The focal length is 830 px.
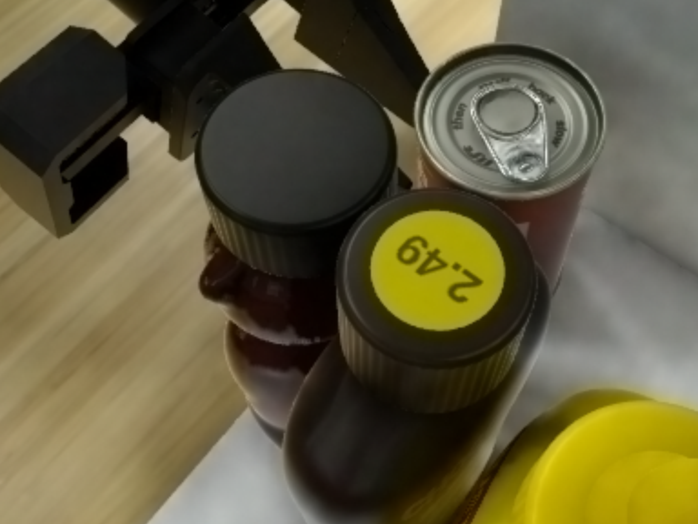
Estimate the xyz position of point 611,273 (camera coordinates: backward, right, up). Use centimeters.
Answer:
(-30.4, 9.9, -0.4)

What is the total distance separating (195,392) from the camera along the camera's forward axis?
12.90 inches

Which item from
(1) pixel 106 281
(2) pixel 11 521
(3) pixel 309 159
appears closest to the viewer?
(3) pixel 309 159

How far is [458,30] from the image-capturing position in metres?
0.410

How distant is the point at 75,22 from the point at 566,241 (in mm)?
277

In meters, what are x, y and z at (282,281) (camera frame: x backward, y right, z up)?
(-0.176, -0.014, -0.004)

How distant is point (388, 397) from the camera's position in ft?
0.463

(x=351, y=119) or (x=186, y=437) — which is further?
(x=186, y=437)

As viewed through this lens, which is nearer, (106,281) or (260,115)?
(260,115)

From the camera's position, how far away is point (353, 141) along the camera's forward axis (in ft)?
0.517

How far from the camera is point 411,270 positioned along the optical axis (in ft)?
0.423

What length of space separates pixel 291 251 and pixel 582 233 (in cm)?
18.6

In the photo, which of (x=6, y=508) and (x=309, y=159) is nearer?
(x=309, y=159)

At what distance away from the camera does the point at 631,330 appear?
293 millimetres

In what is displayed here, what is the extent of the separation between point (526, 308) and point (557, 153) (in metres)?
0.113

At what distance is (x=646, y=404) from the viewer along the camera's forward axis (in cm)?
11.9

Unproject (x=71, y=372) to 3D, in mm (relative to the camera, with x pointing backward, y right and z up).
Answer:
(-333, -108, -43)

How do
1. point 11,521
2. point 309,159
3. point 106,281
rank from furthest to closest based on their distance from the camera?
point 106,281, point 11,521, point 309,159

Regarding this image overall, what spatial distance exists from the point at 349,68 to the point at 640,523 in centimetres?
22.5

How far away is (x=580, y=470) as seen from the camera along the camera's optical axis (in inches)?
4.52

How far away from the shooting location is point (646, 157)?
275 mm

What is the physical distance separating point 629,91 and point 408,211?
15.5 cm

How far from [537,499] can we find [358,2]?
199 mm
